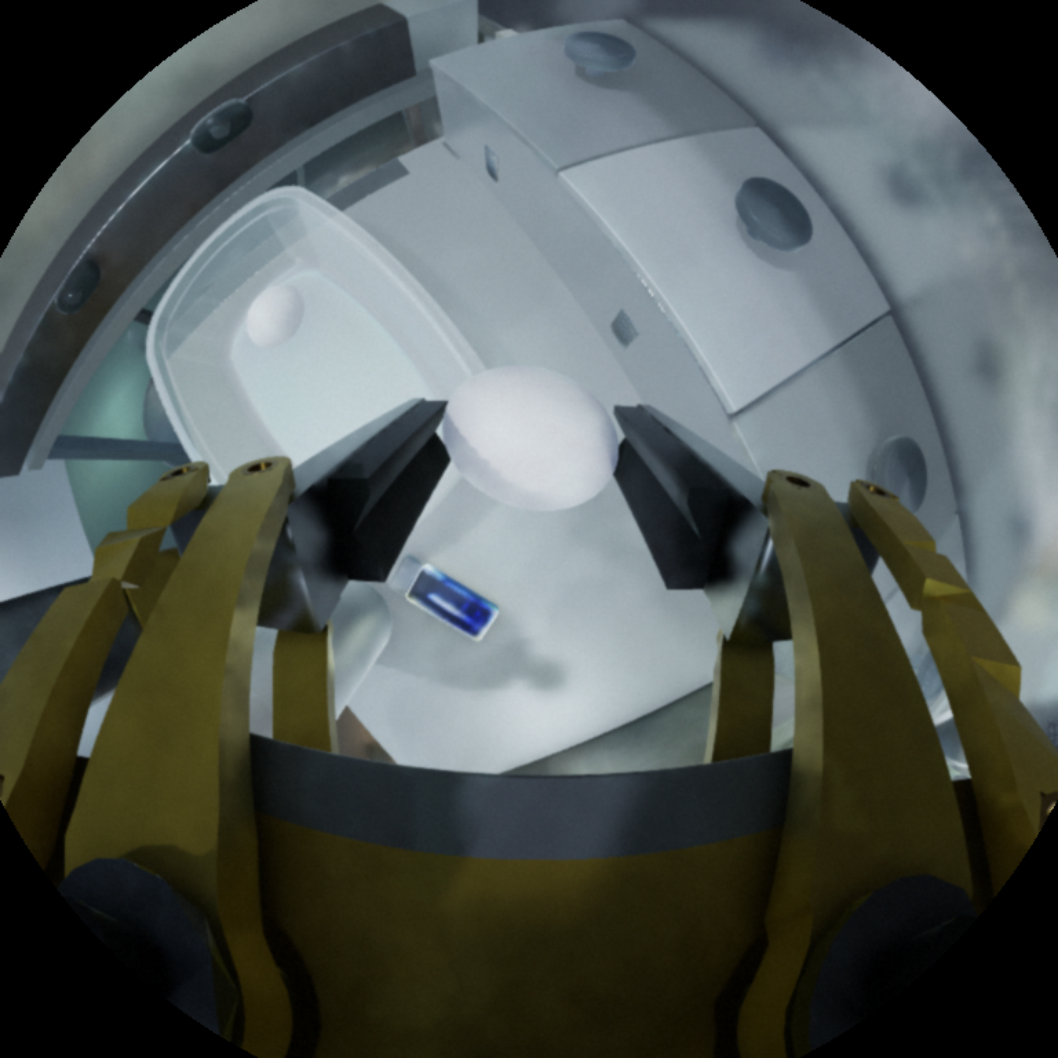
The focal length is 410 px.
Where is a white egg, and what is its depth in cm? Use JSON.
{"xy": [496, 445], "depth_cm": 10.2}
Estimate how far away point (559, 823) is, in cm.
1.7
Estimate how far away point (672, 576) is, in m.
0.07
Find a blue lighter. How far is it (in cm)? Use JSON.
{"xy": [482, 612], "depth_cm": 27.0}
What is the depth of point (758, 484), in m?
0.06
